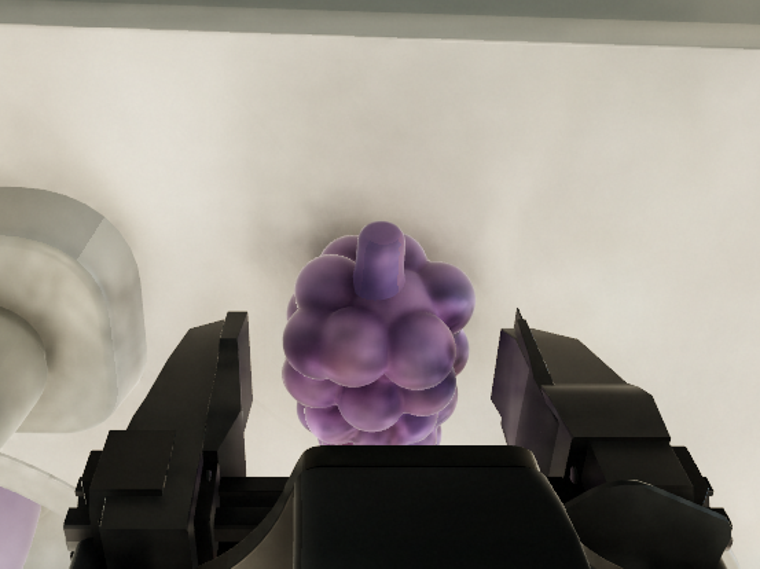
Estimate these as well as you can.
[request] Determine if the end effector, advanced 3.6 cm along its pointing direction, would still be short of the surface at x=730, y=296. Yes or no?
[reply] No
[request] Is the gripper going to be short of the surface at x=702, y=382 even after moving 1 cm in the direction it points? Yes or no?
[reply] Yes
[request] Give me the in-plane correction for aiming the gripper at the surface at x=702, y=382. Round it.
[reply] The move is 8 cm right and 3 cm down.
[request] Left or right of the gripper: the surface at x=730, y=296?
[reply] I'm going with right.
